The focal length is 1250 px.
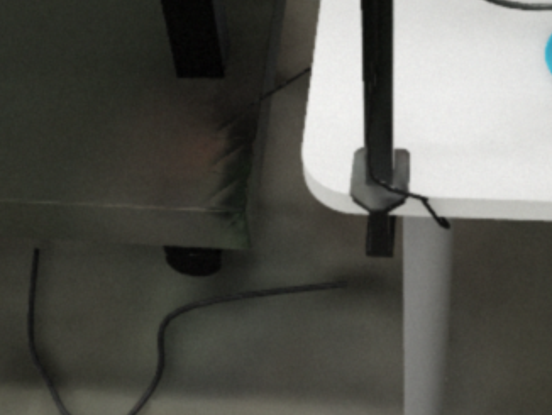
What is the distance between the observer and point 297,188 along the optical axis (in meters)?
1.87

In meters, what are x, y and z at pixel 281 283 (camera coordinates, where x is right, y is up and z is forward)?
(0.008, -0.108, 1.769)

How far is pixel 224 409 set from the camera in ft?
5.44

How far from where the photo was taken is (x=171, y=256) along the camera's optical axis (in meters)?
1.75

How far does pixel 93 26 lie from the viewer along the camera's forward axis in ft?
5.99

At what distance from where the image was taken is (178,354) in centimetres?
171.3

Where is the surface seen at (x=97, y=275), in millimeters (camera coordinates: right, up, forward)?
(-261, -99, 1804)

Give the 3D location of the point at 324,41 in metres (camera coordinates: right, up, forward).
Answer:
(0.043, 0.151, 1.139)

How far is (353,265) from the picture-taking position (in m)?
1.78

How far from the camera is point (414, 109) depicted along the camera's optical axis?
1.08 m

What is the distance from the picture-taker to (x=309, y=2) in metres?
2.10

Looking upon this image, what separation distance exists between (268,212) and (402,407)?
0.37 meters

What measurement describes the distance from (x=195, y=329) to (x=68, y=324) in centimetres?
18.4

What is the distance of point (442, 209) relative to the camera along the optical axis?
103.7cm
